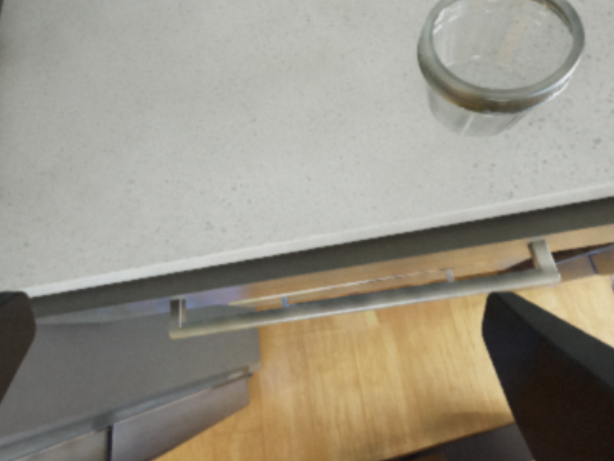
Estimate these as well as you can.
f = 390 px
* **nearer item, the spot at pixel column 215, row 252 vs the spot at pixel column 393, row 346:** the spot at pixel column 215, row 252
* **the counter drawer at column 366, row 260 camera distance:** 32.4 centimeters
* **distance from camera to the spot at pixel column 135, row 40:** 35.7 centimeters
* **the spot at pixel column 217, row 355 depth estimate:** 89.1 centimeters
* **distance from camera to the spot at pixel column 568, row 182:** 26.5 centimeters
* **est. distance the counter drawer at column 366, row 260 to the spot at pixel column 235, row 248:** 10.4 centimeters
